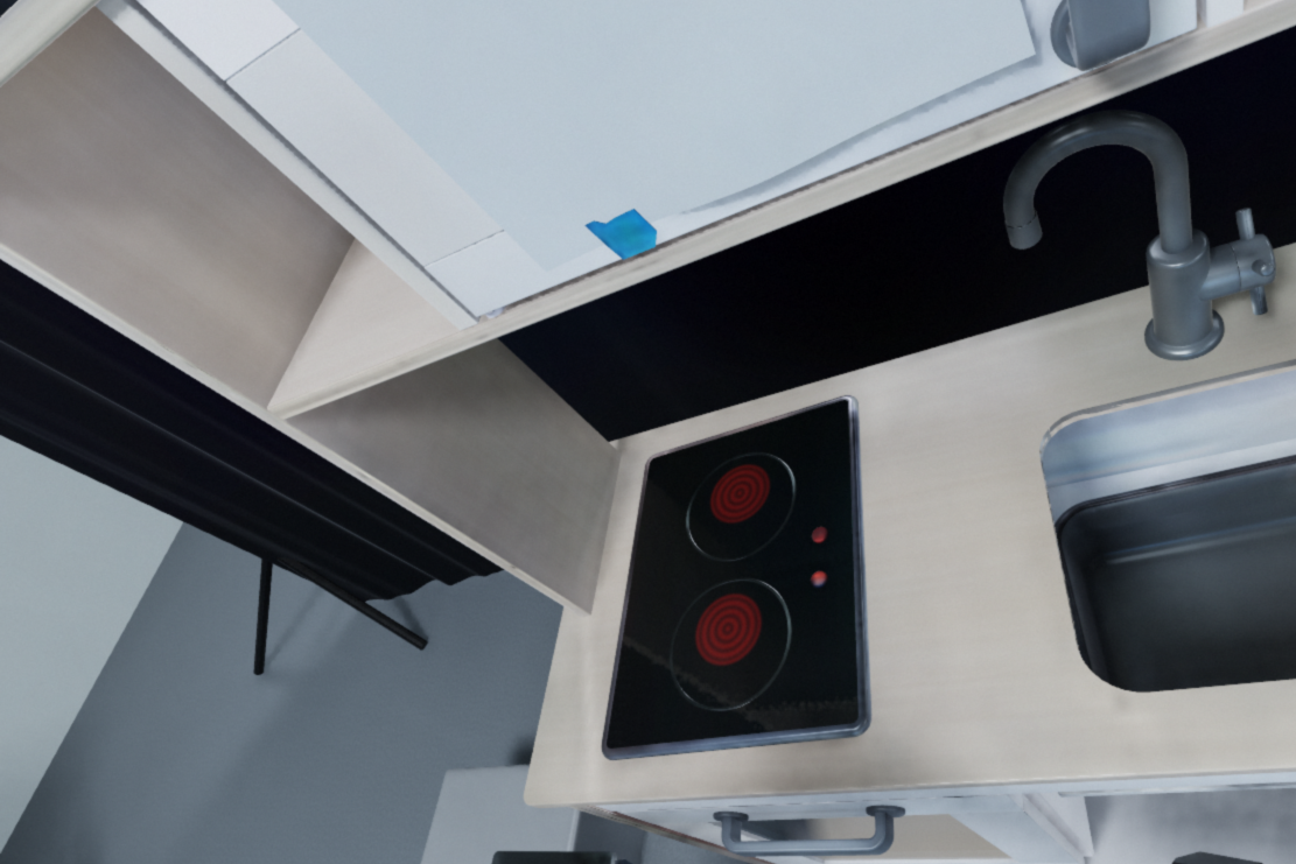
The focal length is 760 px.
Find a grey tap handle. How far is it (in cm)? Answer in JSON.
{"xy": [1258, 250], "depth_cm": 46.5}
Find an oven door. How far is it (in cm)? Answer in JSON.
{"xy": [806, 842], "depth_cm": 55.5}
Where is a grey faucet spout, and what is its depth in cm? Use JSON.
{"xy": [1174, 202], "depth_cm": 43.8}
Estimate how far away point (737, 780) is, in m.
0.514
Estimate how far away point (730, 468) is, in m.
0.666
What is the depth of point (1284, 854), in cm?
68.8
